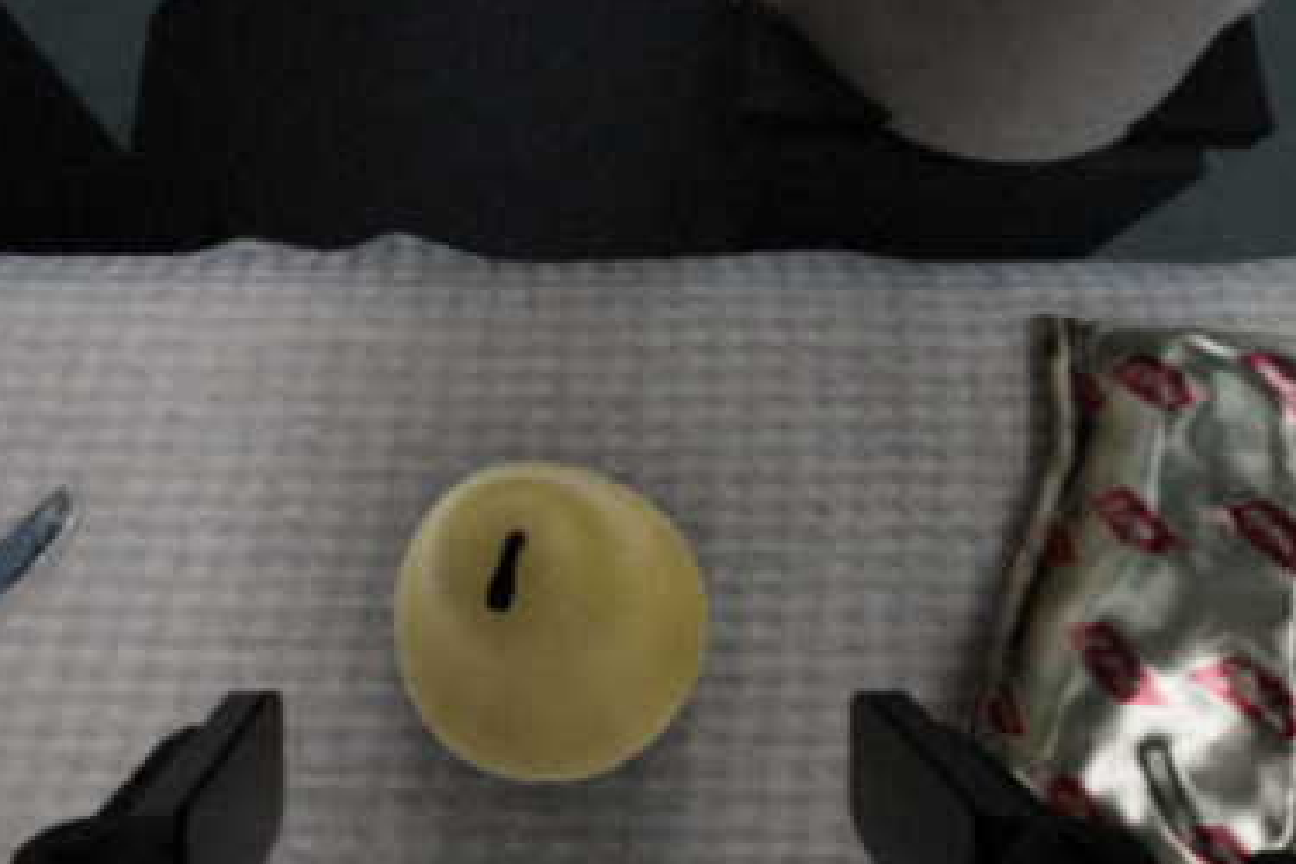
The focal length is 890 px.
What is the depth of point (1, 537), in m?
0.257
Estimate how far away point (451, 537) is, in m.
0.168
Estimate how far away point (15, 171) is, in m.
0.469
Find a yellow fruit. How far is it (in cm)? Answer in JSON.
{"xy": [596, 613], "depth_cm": 16.8}
